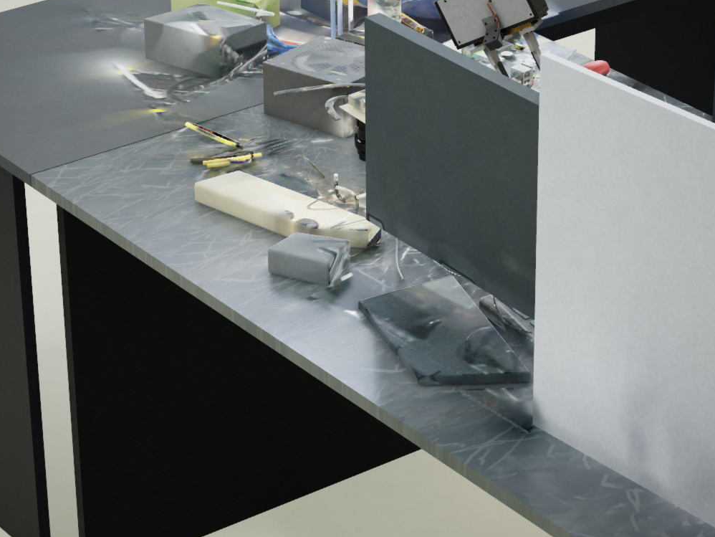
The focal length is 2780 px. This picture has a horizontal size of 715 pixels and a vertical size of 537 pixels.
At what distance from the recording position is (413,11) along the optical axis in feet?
15.019

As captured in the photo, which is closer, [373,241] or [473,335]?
[473,335]

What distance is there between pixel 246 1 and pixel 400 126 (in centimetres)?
96.0

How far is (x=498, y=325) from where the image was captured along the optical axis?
368.1cm

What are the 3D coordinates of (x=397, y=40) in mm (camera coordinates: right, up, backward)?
(52, 296, -3612)

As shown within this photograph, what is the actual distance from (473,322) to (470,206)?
0.580 ft

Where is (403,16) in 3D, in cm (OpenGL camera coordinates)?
(7.5, 41.0, -452.1)

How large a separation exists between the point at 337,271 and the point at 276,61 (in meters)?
0.568

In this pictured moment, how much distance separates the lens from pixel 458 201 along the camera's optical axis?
3.600 m

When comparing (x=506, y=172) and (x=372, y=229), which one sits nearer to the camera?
(x=506, y=172)

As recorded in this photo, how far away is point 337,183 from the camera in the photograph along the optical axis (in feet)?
13.044

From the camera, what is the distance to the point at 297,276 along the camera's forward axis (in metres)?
3.811

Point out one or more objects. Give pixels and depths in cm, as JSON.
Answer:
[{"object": "cream power strip", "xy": [228, 193], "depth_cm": 398.8}, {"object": "small grey block", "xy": [304, 257], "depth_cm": 379.3}]

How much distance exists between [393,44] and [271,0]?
0.996 metres

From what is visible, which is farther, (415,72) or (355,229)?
(355,229)

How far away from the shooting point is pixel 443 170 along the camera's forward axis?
3.608 metres

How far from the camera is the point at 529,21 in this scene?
4229 millimetres

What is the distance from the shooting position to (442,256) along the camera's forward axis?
12.035ft
